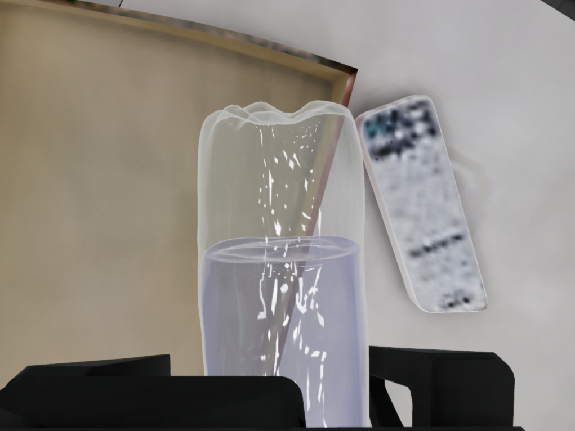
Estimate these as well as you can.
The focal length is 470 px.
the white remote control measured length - 0.14 m.
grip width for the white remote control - 0.05 m.
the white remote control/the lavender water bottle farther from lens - The white remote control.
